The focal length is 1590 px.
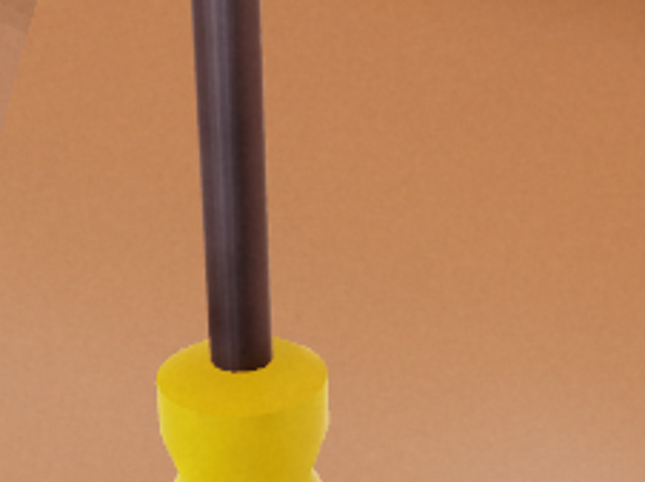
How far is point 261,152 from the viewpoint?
0.079 metres

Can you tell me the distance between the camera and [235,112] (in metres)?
0.078

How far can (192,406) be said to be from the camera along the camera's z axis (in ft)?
0.269

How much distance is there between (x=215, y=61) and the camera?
0.252ft

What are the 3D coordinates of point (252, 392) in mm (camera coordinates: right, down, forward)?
(-4, 8, 82)

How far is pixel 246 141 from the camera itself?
7.9 cm

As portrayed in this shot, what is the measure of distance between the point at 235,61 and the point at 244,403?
0.018m

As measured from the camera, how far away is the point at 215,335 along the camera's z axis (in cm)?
8.3

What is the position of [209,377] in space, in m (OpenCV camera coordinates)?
(-0.006, 0.007, 0.083)

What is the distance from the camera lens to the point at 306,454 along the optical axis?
3.31 inches

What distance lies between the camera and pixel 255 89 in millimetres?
78

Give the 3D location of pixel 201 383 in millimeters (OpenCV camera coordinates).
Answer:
(-6, 7, 83)

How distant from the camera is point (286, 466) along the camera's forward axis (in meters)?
0.083
